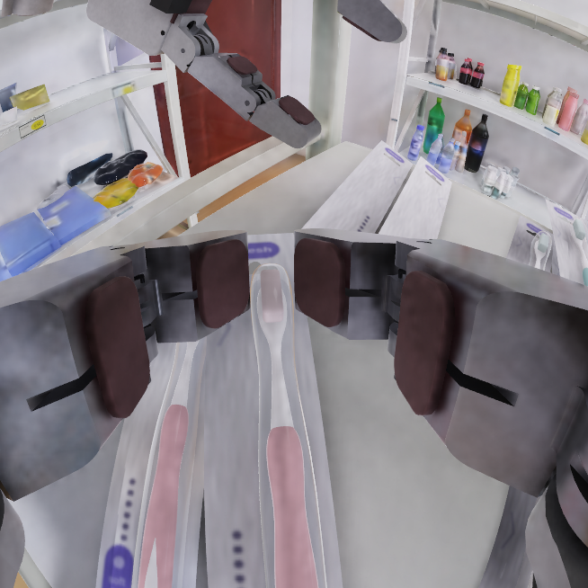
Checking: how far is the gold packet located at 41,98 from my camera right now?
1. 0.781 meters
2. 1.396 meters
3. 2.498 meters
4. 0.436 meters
1.

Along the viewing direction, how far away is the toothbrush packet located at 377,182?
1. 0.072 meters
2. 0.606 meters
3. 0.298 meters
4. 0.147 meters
3.

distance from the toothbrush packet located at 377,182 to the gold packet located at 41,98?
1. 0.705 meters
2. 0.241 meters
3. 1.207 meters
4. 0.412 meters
3.

